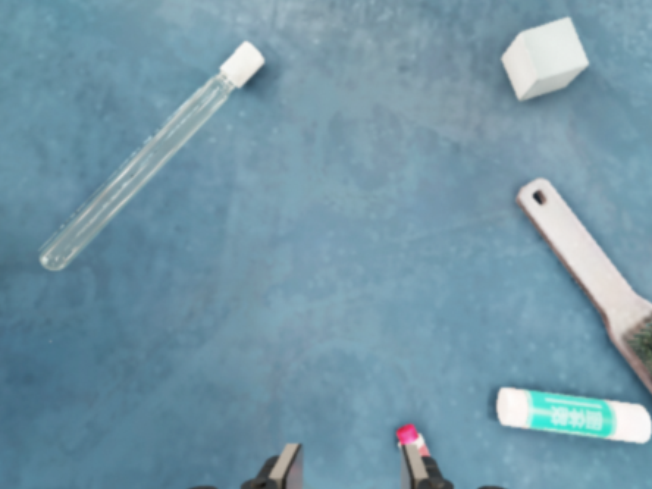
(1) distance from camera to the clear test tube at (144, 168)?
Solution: Around 12.1 inches.
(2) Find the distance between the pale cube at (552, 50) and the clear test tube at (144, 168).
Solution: Approximately 11.5 inches.
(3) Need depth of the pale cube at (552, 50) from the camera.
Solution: Estimated at 10.5 inches.
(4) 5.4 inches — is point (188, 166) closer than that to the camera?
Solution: Nope.
